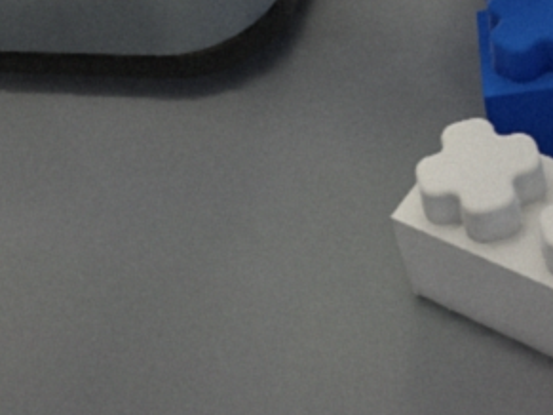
Query: Between the spot at pixel 515,400 and the spot at pixel 149,219, which is further from where the shot was taken?
[A] the spot at pixel 149,219
[B] the spot at pixel 515,400
Result: [A]
Query: What is the direct line distance between the spot at pixel 109,115 and the spot at pixel 515,400?
[A] 0.8 m
[B] 1.4 m
Result: [A]
Query: Can you tell how far the spot at pixel 130,248 is from the camera?
[A] 1.7 m
[B] 3.0 m
[C] 5.2 m
Result: [A]
Query: From the spot at pixel 130,248, how far is the spot at pixel 512,2, in metres? Roughly is fine.
Result: 0.6 m
